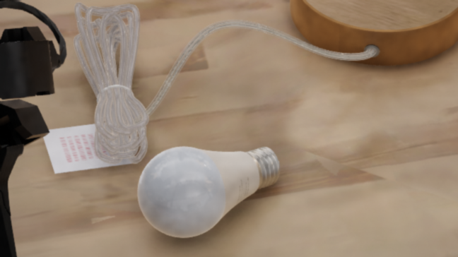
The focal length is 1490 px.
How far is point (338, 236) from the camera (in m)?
0.988
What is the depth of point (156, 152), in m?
1.043
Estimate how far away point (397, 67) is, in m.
1.107
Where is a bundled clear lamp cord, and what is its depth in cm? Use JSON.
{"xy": [85, 140], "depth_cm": 104.7}
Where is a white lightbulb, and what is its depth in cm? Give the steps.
Location: (179, 198)
Opposite edges: (208, 150), (208, 229)
Span in the image = 229 − 150 = 79 px
Real span ≈ 5.2 cm
Depth = focal length × real span ÷ span in the image = 1490 × 5.2 ÷ 79 = 98.1 cm
